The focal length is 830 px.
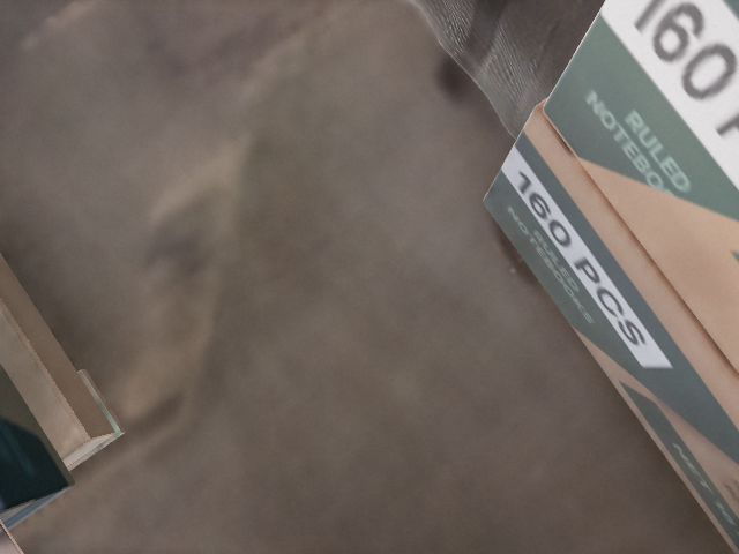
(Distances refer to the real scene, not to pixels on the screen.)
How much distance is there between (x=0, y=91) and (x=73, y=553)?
0.566 meters

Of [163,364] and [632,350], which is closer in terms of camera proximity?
[632,350]

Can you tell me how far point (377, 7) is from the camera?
1.032 meters

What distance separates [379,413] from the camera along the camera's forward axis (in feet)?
3.213

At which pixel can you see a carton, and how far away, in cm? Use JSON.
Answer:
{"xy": [684, 384], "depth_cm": 62.0}

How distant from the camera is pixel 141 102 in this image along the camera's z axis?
1.026 meters

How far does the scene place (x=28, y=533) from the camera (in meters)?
0.974

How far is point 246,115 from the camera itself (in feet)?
3.351

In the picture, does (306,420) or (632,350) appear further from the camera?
(306,420)

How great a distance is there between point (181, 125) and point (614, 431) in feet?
2.082

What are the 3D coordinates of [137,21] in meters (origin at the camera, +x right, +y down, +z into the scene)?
(-0.288, -0.318, 1.037)

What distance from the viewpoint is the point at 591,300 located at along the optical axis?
0.708 m

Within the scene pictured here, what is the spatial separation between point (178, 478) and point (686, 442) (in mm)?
569

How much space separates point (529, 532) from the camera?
0.961 meters

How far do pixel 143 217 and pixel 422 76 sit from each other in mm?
380

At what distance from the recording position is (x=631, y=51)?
38.8cm

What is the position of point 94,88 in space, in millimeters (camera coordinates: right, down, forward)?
(-340, -233, 1030)
